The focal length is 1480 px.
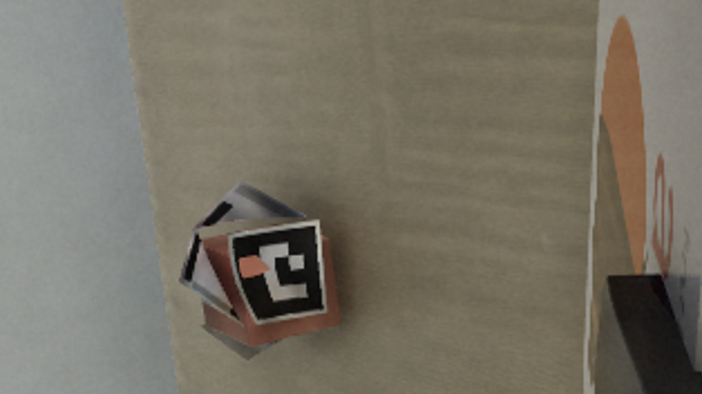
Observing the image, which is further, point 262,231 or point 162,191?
point 162,191

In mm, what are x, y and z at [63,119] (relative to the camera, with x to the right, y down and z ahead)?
(-112, -30, 582)

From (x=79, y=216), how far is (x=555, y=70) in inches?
12.16

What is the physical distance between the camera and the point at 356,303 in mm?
414

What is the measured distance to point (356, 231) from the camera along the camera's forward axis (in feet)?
1.337

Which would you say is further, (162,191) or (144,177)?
(144,177)

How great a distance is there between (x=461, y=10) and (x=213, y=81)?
0.452 ft

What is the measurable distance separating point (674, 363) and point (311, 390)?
12.19 inches

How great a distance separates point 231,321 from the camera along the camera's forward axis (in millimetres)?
415

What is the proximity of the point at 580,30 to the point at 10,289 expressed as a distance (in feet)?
1.071

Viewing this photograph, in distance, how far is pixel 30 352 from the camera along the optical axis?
58.2cm

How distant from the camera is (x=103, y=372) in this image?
60.0cm

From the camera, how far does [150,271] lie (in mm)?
607

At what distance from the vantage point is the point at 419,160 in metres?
0.374

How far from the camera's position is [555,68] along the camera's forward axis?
0.322 meters

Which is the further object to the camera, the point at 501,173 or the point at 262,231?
the point at 262,231

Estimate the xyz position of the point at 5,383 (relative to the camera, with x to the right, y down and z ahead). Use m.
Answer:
(-0.133, 0.072, 0.578)

